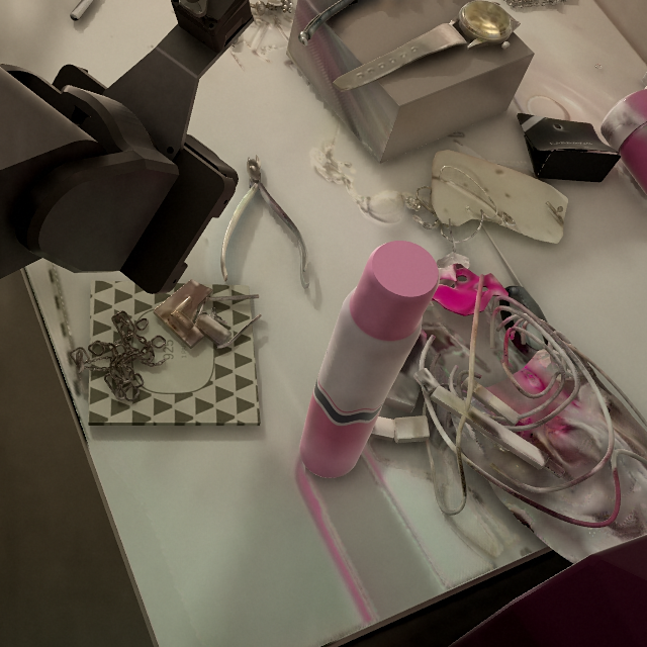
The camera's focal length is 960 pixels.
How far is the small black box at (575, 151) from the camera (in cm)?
67.4
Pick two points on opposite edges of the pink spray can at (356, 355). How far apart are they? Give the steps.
Physical size ≈ 3.5 cm
Endpoints: (328, 344), (399, 372)
Apparent size = sqrt((399 - 328)^2 + (372 - 344)^2) = 76 px
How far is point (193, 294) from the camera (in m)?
0.568
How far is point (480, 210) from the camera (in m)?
0.637
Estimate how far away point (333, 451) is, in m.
0.501
